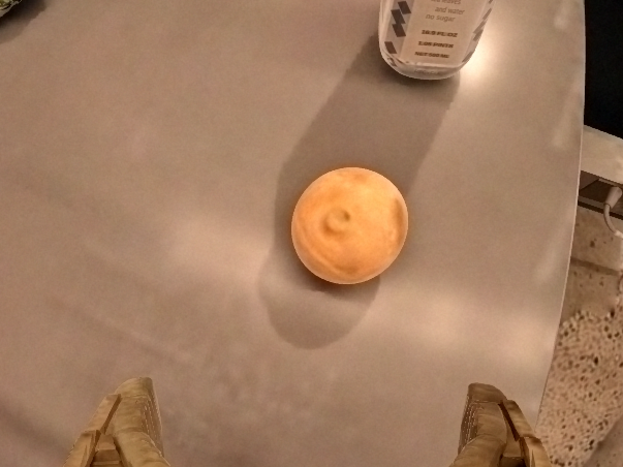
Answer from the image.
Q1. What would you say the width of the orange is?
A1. 2 in.

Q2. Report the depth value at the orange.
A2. 8 in.

